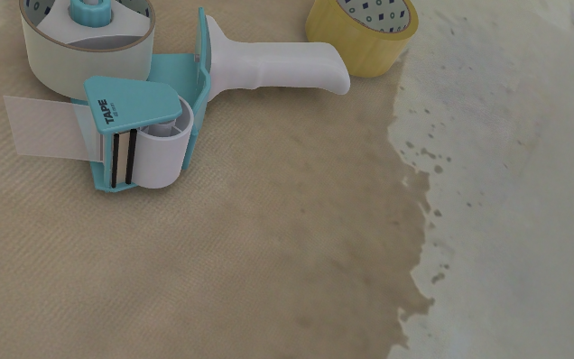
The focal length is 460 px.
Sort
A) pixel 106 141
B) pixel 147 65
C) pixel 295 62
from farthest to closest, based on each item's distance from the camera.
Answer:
1. pixel 295 62
2. pixel 147 65
3. pixel 106 141

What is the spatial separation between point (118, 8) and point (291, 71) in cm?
12.7

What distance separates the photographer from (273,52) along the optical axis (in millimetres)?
342

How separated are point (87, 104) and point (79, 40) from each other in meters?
0.046

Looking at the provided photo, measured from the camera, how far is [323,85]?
14.47 inches

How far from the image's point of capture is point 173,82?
348 millimetres

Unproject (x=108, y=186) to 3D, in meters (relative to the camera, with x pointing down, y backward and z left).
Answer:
(0.004, -0.281, 0.109)

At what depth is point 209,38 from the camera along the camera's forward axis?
318 mm

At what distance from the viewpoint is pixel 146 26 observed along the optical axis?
30.8cm

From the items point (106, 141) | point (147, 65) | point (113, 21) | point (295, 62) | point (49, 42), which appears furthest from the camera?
point (295, 62)

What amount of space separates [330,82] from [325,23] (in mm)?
74

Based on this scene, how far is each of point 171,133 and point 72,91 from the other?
3.34 inches

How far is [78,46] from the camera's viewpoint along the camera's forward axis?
286 millimetres

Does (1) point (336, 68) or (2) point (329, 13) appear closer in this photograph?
(1) point (336, 68)

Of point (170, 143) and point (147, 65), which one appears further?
point (147, 65)

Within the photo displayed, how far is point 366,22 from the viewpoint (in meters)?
0.474

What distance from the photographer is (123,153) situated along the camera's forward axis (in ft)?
0.864

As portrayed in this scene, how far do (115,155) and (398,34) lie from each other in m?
0.268

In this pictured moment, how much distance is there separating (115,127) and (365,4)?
1.035ft

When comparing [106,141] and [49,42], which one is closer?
[106,141]

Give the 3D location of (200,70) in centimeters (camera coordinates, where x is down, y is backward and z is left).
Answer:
(-7.3, -30.7, 5.8)

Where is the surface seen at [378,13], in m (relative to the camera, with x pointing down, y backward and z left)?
(-0.166, -0.461, -0.092)

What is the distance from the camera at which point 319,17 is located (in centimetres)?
41.2
